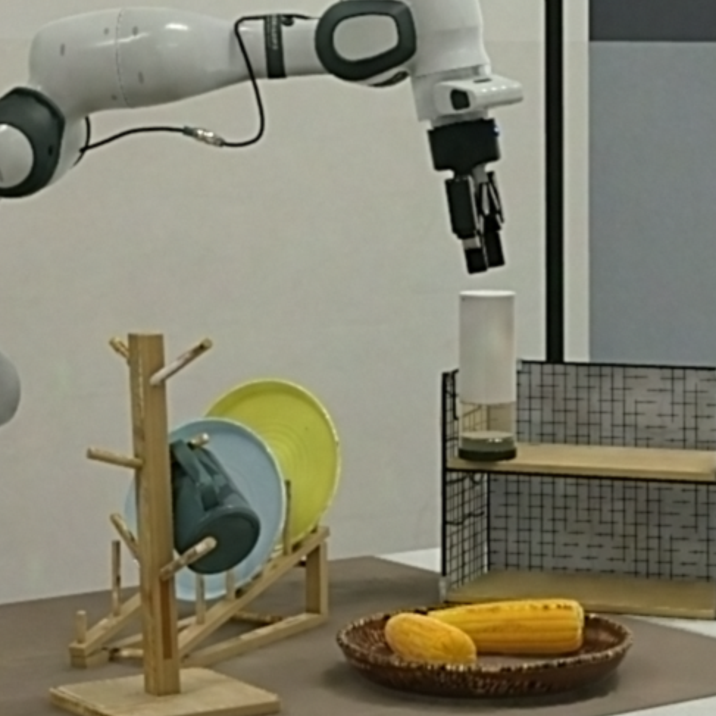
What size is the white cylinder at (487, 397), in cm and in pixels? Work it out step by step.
Actual size ≈ 18.2 cm
Edge pixels: (487, 291), (487, 461)
Size in pixels = 461 - 291 = 170 px
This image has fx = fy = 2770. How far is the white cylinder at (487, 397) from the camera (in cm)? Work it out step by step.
Depth = focal length * actual size / size in pixels = 2770 * 18.2 / 170 = 296.6 cm
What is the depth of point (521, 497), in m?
3.12
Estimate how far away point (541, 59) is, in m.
4.25
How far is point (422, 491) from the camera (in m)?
4.14
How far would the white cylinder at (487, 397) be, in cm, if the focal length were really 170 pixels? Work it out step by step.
Depth = focal length * actual size / size in pixels = 170 * 18.2 / 170 = 18.2 cm
